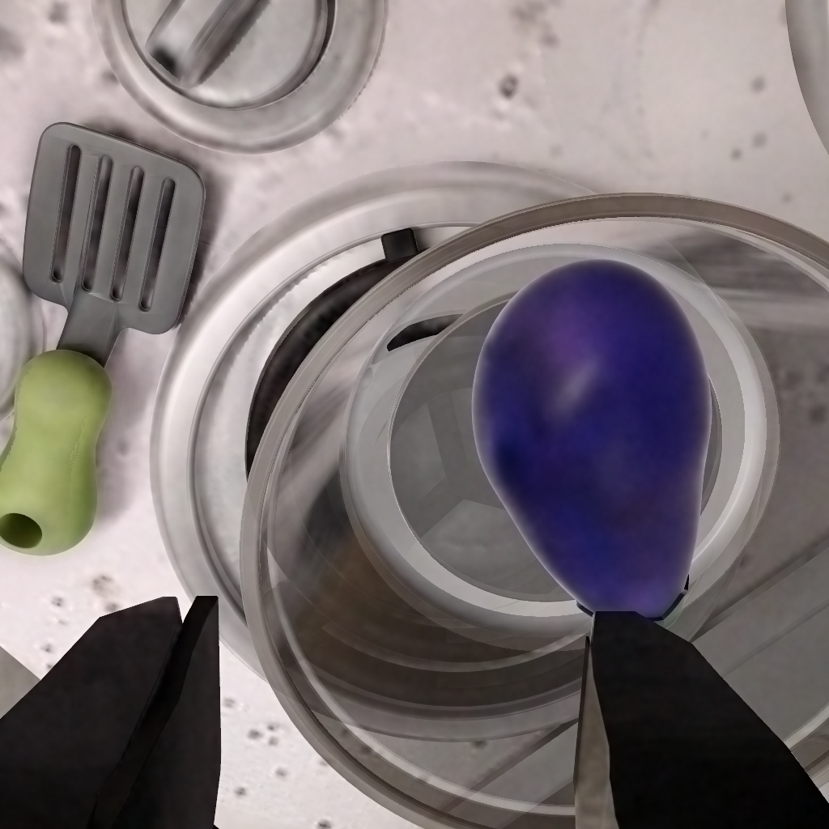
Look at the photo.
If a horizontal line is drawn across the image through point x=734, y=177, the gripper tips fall below it.
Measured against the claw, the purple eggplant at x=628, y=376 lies right.
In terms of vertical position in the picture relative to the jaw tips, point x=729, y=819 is further down.
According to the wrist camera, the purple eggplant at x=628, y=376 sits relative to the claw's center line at 24 millimeters up.
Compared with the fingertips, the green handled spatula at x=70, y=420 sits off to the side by 66 millimeters to the left.
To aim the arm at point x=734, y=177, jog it 68 millimeters to the right and 43 millimeters up.
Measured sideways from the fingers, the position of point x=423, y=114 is 4 millimeters to the right.
